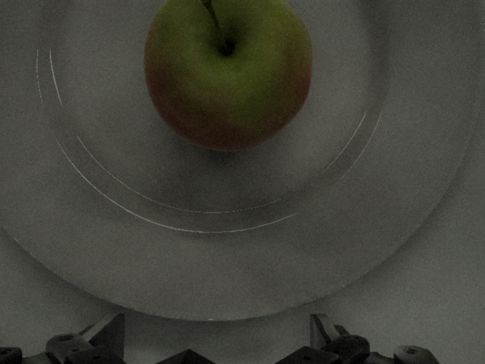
Sideways and up-down adjustment to point the claw at pixel (9, 289)? Answer in cm.
Answer:
left 11.1, then up 1.5
how far is pixel (48, 273) off the gripper centerline, left or right? Answer in cm.
Answer:
left 9.1
How far forward is pixel (9, 289), measured from the fingertips along where the gripper points? Answer in cm. Number only.
Answer:
1.0
Tell me the sideways offset of pixel (22, 299) relative to the end effector. Answer in cm.
Answer:
left 10.4
In the direction the gripper is pointing, how far off is pixel (48, 273)? Answer in cm. Number only.
Answer:
1.0
Determine, in the wrist camera frame, whether the TCP must shift up or down to point straight at pixel (22, 299).
Answer:
up
